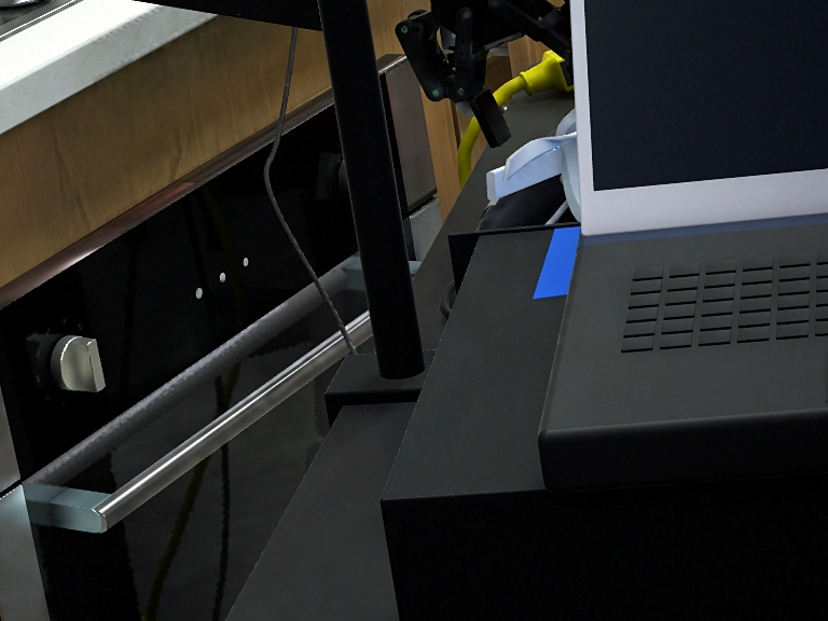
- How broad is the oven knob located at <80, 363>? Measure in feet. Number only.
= 0.1
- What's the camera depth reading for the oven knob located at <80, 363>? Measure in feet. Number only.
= 7.2
